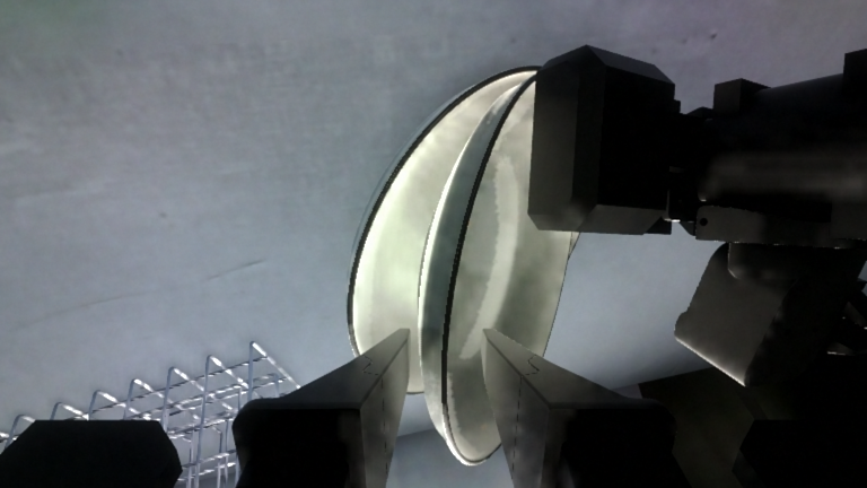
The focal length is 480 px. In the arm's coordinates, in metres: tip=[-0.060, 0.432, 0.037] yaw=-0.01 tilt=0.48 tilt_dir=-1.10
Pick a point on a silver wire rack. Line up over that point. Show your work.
Silver wire rack: pixel (239, 383)
Spot straight below the gripper: (433, 292)
Error right in the picture ~ -0.119 m
Error up in the picture ~ -0.145 m
Picture right, in the arm's axes = (cos(yaw), sin(yaw)) = (cos(-0.01), sin(-0.01)) = (1.000, -0.010)
Picture up, in the arm's axes = (-sin(yaw), cos(yaw)) = (0.010, 1.000)
Move = error right * picture right + error up * picture up = -0.119 * (1.000, -0.010) + (-0.145) * (0.010, 1.000) = (-0.120, -0.144) m
Target = tip + move = (-0.060, 0.432) + (-0.120, -0.144) = (-0.180, 0.288) m
Distance to move = sqrt((-0.120)**2 + (-0.144)**2) = 0.187 m
Lined up before the move (within 0.02 m)? 0.187 >= 0.02, so no
